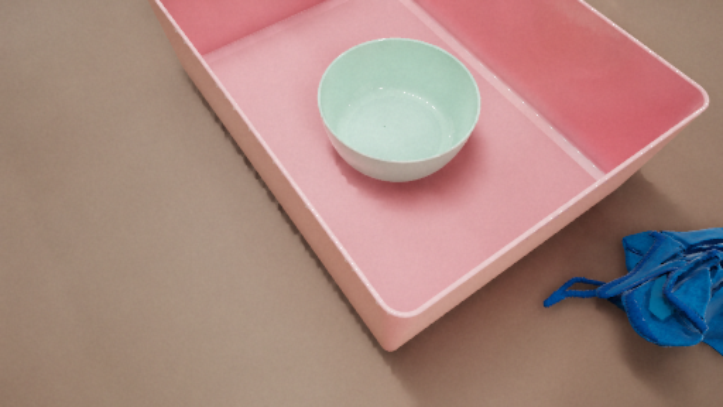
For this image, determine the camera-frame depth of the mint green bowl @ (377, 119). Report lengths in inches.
15.9 in

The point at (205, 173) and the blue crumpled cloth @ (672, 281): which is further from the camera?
the point at (205, 173)

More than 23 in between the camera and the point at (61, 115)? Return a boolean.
false

